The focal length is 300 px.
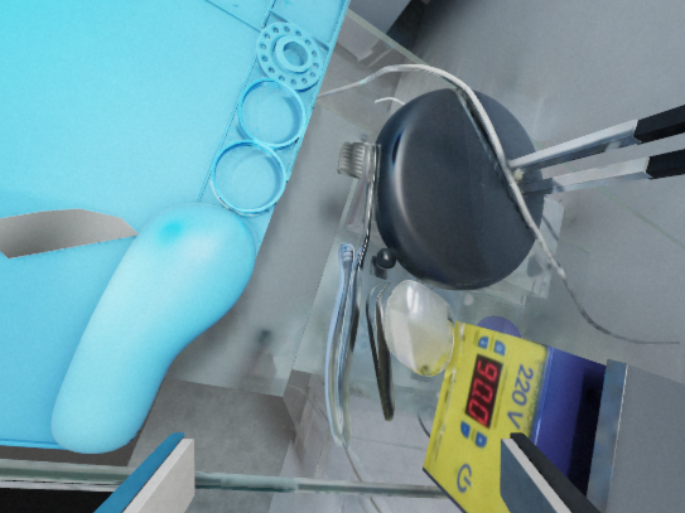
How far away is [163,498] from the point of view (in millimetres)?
78

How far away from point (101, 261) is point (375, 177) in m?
0.15

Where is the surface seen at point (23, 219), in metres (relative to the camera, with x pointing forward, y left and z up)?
(0.134, 0.140, 0.018)

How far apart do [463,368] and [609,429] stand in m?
0.08

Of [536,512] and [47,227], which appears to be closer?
[536,512]

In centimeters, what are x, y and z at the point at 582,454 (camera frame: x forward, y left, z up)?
(17.0, -13.3, -10.7)

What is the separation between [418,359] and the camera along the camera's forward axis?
7.85 inches

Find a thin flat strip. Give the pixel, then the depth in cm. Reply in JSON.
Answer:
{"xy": [88, 231], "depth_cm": 14.3}

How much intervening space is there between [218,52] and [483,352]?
0.24m

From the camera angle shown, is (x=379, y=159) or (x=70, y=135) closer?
(x=70, y=135)

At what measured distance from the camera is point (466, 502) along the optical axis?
0.590 feet

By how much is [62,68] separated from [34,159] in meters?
0.04

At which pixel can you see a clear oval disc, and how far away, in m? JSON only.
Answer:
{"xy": [432, 348], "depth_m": 0.206}

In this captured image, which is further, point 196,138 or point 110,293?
point 196,138

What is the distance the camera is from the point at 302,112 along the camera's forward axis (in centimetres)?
17.6

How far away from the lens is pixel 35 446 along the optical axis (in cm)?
13.9

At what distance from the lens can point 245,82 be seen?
167mm

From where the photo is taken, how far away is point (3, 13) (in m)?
0.13

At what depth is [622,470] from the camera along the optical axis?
137 mm
